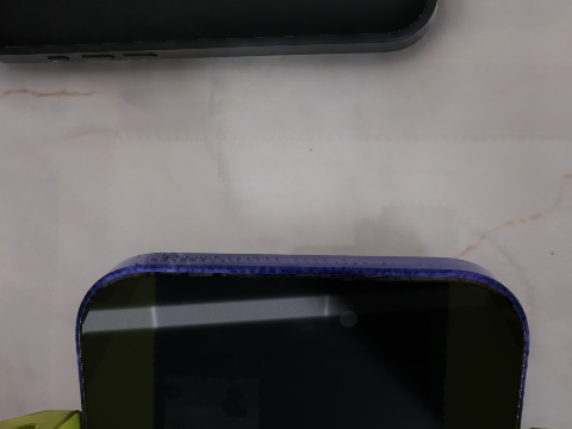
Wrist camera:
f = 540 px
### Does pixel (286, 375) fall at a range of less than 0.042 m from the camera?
No.

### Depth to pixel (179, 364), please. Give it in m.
About 0.086 m.

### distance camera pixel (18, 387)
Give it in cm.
About 17.6 cm.

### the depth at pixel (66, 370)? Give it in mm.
About 173 mm.

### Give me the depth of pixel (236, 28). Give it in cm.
About 16.4 cm.

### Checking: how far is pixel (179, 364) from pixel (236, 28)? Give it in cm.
About 11.2 cm.

